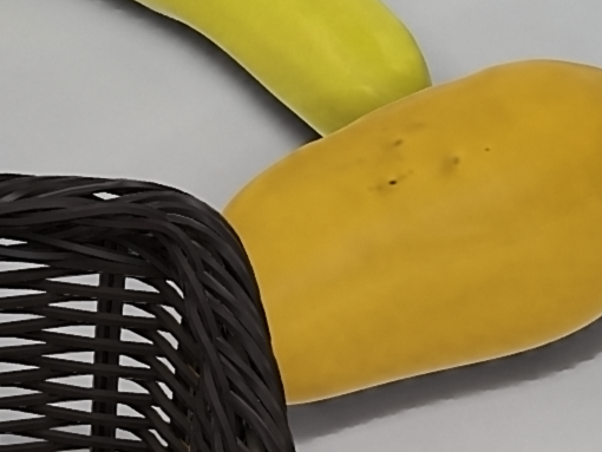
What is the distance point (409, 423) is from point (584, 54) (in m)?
0.142

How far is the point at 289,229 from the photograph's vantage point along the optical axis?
768 mm

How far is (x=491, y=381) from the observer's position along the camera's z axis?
794 mm

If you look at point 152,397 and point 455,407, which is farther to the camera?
point 455,407

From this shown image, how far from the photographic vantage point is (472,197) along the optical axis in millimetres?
770

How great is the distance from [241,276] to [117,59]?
22.5cm

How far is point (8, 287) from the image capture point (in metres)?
0.707

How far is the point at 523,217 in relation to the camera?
30.32 inches

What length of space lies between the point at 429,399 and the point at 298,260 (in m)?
0.050

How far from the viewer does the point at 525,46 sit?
0.890m

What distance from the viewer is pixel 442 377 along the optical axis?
0.796 meters

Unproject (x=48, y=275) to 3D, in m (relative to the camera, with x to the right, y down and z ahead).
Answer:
(-0.050, 0.010, 0.704)

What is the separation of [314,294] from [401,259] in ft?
0.068

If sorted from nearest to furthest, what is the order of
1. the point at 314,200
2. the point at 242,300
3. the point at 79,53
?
the point at 242,300, the point at 314,200, the point at 79,53

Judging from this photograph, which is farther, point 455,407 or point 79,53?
point 79,53

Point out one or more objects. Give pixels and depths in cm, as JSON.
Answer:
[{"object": "yellow orange mango", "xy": [529, 182], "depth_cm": 77.3}]

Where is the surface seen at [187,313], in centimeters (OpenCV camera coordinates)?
(-2.1, 1.6, 67.1)

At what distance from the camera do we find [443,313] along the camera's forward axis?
769mm
